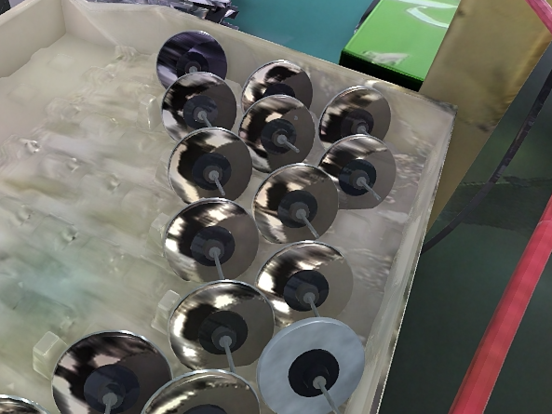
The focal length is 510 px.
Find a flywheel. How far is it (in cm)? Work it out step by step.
Location: (244, 315)
Opposite edges: (168, 322), (274, 329)
Apparent span = sqrt((274 - 168)**2 + (329 - 322)**2) = 106 px
Physical span ~ 3.9 cm
Distance = focal length * physical span / apparent span = 510 * 3.9 / 106 = 18.8 cm
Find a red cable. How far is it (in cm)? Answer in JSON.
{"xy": [492, 349], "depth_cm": 7.9}
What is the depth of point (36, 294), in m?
0.204
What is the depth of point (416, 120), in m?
0.260
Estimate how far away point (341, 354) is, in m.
0.176
